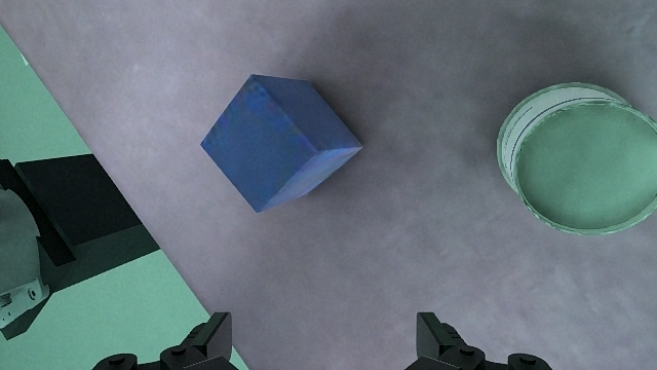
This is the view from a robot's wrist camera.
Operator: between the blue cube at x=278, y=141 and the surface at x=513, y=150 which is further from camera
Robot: The blue cube at x=278, y=141.
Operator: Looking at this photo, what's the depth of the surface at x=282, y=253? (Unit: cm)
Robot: Somewhere near 36.7 centimetres.
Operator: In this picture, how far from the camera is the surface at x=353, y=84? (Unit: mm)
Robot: The depth is 308 millimetres.
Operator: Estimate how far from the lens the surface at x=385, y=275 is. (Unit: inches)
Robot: I'd estimate 12.9 inches.
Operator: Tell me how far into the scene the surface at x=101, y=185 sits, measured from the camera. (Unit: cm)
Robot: About 59.4 centimetres from the camera.
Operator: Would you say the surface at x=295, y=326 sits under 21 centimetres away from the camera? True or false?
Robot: false
